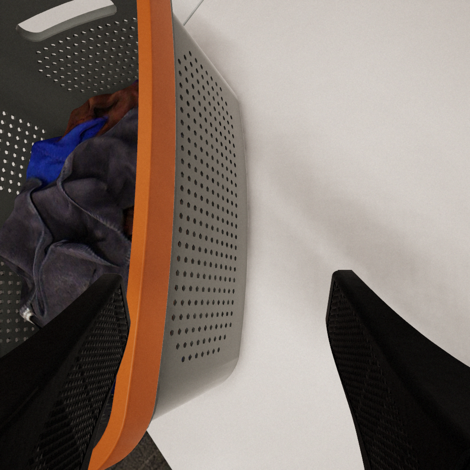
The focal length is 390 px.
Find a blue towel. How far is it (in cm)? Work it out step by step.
Position in the image: (57, 151)
Opposite edges: (29, 174), (91, 115)
Apparent size = √((91 - 29)² + (174 - 115)²) = 86 px
True size ≈ 9.0 cm
Depth = focal length · true size / apparent size = 390 · 9.0 / 86 = 40.8 cm
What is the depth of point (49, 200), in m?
0.378
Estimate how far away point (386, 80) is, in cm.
37.6
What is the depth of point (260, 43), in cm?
43.9
